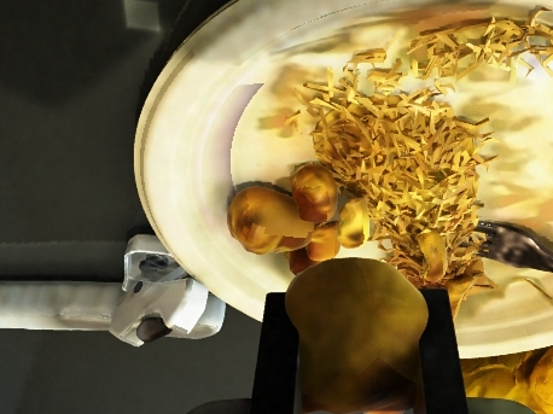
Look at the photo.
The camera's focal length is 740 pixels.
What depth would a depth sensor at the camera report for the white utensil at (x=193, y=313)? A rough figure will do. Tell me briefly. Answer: About 13 inches.
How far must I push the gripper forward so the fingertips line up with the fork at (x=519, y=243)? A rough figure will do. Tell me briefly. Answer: Approx. 6 inches.
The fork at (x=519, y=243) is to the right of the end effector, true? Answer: yes
